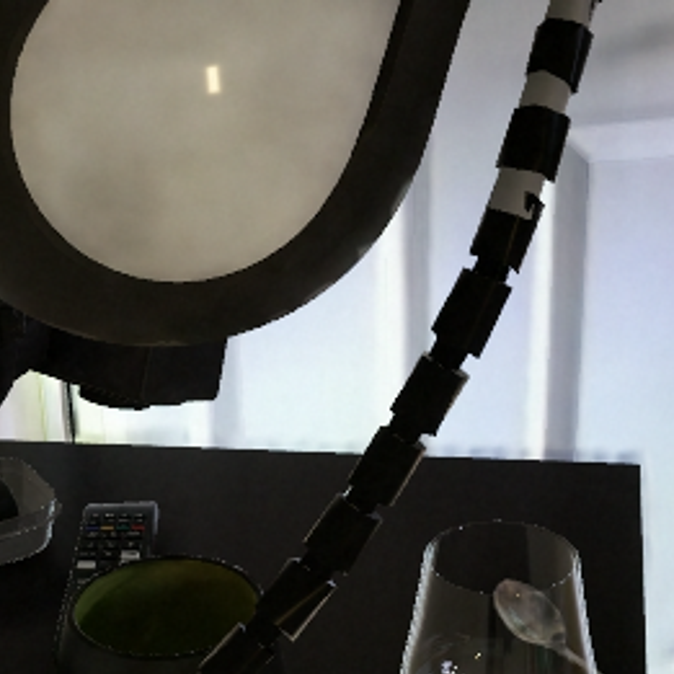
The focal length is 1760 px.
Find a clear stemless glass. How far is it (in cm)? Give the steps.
Pixel: (502, 590)
Edges: (406, 646), (591, 646)
Apparent size = 591 − 406 = 185 px
Real size ≈ 8.4 cm
Depth = focal length × real size ÷ apparent size = 1760 × 8.4 ÷ 185 = 79.9 cm
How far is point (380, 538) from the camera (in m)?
1.05
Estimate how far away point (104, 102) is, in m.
0.30
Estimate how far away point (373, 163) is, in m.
0.32
